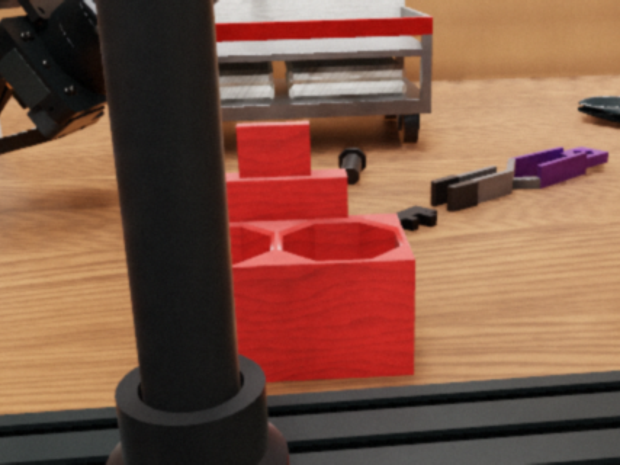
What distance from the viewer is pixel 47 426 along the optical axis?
0.251m

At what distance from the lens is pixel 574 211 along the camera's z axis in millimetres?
491

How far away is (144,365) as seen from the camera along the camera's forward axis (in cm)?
19.5

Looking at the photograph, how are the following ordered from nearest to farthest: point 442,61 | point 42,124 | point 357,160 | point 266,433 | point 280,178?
point 266,433, point 280,178, point 42,124, point 357,160, point 442,61

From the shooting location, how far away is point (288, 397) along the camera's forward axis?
0.852 ft

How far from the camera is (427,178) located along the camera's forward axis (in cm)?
57.3

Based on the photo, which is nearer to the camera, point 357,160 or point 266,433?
point 266,433

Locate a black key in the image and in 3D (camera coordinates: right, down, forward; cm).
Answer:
(424,217), at (6.7, -0.9, 47.1)

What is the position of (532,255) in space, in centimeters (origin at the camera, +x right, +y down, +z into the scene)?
(11.8, 1.2, 42.4)

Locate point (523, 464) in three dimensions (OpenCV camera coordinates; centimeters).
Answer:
(5.9, 6.4, 22.2)

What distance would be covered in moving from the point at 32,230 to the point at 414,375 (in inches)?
11.09

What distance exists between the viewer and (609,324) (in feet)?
1.128

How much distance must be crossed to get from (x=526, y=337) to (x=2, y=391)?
21.0 centimetres

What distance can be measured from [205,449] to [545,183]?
1.317ft

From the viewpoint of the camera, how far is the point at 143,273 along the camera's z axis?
184mm

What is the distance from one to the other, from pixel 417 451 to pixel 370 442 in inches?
0.68

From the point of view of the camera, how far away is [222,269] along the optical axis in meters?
0.189

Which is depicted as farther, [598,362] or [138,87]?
[598,362]
